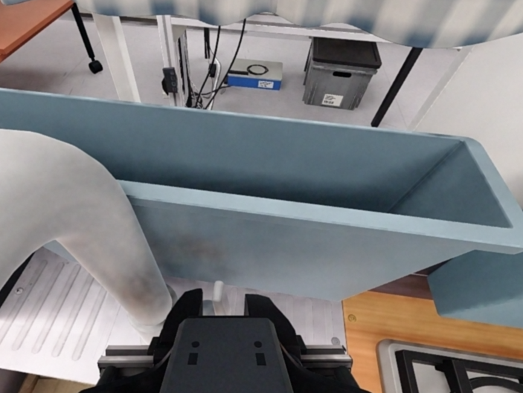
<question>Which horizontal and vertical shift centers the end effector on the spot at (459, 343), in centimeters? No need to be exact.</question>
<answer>right 21 centimetres; down 8 centimetres</answer>
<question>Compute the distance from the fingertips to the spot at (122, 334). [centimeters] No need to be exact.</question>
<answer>about 13 centimetres</answer>
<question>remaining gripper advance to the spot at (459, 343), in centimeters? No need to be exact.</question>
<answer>about 7 centimetres</answer>
